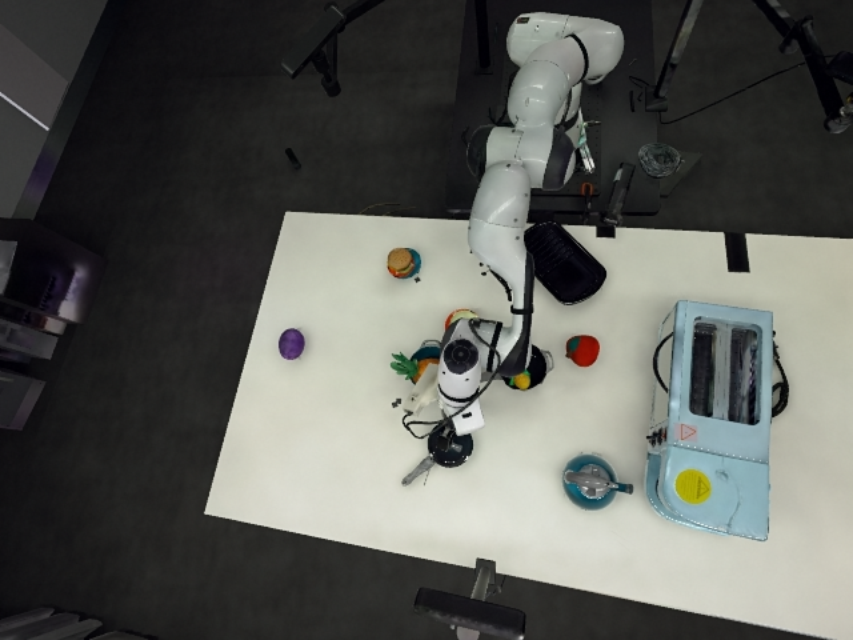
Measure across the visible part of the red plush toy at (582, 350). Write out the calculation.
Physical size ≈ 7.6 cm
Edge pixels: (566, 350), (599, 350)
Size in pixels = 599 - 566 = 33 px
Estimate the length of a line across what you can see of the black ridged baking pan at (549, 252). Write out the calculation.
Physical size ≈ 15.3 cm
Edge pixels: (539, 281), (579, 242)
Size in pixels = sqrt((579 - 539)^2 + (281 - 242)^2) = 56 px
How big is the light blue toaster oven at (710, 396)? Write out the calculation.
Physical size ≈ 45.3 cm
Edge pixels: (705, 531), (715, 304)
Size in pixels = sqrt((715 - 705)^2 + (531 - 304)^2) = 227 px
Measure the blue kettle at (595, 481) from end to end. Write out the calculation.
Physical size ≈ 12.3 cm
Edge pixels: (575, 505), (611, 465)
Size in pixels = sqrt((611 - 575)^2 + (505 - 465)^2) = 54 px
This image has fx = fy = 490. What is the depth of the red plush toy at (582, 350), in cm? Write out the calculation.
Distance = focal length * physical size / size in pixels = 490 * 7.6 / 33 = 112.8 cm
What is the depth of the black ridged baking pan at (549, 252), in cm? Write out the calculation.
Distance = focal length * physical size / size in pixels = 490 * 15.3 / 56 = 133.9 cm
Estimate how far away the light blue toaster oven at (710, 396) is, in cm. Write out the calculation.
Distance = focal length * physical size / size in pixels = 490 * 45.3 / 227 = 97.8 cm
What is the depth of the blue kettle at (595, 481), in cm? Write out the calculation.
Distance = focal length * physical size / size in pixels = 490 * 12.3 / 54 = 111.6 cm
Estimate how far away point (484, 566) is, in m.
1.125
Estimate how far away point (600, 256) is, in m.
1.322
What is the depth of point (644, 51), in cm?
150.5
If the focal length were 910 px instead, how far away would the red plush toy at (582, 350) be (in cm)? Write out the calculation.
Distance = focal length * physical size / size in pixels = 910 * 7.6 / 33 = 209.6 cm
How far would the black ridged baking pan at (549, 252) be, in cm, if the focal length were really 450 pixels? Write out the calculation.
Distance = focal length * physical size / size in pixels = 450 * 15.3 / 56 = 122.9 cm
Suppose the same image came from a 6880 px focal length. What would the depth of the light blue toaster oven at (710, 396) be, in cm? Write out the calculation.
Distance = focal length * physical size / size in pixels = 6880 * 45.3 / 227 = 1373.0 cm
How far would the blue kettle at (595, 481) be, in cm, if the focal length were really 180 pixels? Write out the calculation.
Distance = focal length * physical size / size in pixels = 180 * 12.3 / 54 = 41.0 cm
